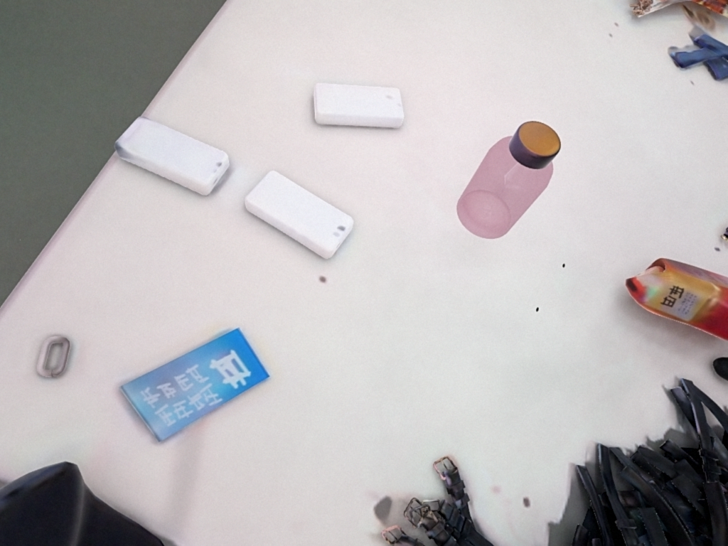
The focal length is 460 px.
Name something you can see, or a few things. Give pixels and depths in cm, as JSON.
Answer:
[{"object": "blue paper packet", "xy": [184, 396], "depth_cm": 56.0}, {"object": "white power bank", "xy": [200, 159], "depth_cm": 68.3}, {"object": "pink bottle", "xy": [488, 216], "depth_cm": 68.5}]

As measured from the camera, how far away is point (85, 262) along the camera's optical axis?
61.7cm

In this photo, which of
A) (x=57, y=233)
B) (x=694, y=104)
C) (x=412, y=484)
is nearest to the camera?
(x=412, y=484)

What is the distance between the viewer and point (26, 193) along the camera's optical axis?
58.02 inches

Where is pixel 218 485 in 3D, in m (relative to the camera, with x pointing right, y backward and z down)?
(-0.166, -0.531, 0.243)

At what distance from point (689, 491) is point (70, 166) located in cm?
179.9

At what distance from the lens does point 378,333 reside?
64.2 centimetres

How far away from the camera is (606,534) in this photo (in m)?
0.550

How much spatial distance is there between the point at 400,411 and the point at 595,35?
951 mm

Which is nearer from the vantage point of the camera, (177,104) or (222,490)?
(222,490)

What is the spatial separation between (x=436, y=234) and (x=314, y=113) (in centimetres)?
29.8

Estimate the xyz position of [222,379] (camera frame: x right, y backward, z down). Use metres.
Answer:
(-0.176, -0.575, 0.132)

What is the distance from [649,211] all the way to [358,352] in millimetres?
596

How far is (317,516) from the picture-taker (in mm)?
534

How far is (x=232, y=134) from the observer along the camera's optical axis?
74.7 cm

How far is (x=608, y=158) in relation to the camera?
868 millimetres

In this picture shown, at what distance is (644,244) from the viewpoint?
2.597 feet
